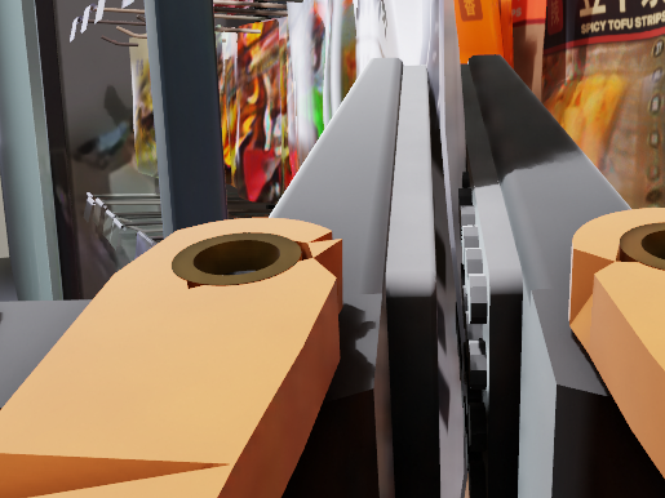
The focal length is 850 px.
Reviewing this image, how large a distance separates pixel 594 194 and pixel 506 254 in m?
0.01

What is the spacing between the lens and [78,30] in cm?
157.1

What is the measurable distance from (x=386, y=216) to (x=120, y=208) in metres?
1.64

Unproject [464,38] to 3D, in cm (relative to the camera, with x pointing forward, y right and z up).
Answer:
(48.1, 7.5, 12.0)

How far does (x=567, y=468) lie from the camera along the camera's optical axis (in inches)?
1.50

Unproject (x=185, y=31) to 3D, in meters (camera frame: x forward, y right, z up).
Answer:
(0.432, -0.072, 0.108)

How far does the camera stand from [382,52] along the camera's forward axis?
152 millimetres

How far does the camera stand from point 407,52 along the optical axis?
0.12 metres

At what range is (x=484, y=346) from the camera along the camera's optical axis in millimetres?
54

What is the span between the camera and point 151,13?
1.432 ft

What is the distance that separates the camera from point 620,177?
0.42 meters

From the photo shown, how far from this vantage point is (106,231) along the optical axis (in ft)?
4.27

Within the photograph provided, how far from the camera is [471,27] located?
471 mm

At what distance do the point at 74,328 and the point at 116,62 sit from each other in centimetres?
165.0

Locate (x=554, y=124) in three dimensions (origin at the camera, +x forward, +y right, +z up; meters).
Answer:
(0.075, 0.020, 0.011)

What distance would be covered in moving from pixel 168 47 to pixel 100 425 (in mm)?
422

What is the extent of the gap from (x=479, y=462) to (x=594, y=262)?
0.082 feet

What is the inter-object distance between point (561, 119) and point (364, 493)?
0.45 metres
